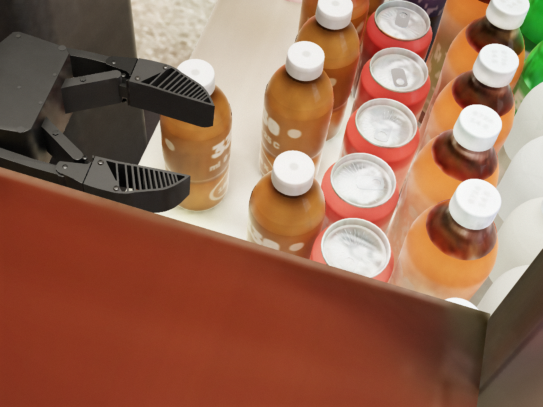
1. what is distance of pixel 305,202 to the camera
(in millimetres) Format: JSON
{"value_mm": 565}
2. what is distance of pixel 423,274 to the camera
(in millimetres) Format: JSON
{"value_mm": 526}
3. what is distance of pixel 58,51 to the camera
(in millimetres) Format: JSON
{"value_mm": 495}
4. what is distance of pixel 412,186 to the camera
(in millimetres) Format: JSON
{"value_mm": 577}
